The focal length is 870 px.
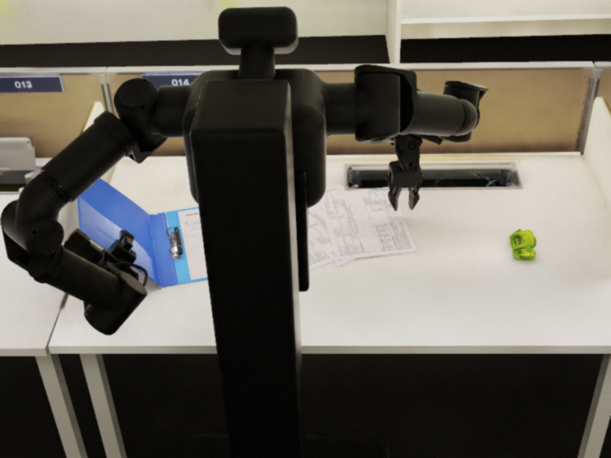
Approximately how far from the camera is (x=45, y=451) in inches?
106.14

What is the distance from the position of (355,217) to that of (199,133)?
3.509 ft

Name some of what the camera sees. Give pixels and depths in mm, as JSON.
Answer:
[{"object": "white printed form", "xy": [350, 232], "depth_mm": 2310}, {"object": "green hole punch", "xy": [523, 242], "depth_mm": 2213}]

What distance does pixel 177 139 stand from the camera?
262.6 cm

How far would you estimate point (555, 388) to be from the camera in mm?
2837

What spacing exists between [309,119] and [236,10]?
273 mm

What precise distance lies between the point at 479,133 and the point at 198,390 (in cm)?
122.3

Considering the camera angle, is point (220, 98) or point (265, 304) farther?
point (265, 304)

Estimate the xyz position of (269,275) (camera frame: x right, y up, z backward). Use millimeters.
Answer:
(-62, -80, -1507)

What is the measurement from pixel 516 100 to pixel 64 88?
4.295ft

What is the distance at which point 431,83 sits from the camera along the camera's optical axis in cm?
248.9

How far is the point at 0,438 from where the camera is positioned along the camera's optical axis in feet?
8.99

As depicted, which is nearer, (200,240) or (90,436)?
(200,240)

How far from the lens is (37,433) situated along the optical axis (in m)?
2.75

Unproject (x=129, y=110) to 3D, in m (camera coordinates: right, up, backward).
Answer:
(-0.329, 0.220, -1.629)

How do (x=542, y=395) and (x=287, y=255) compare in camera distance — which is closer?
(x=287, y=255)

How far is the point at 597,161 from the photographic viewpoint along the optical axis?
244.8cm

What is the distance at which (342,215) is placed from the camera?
2.37m
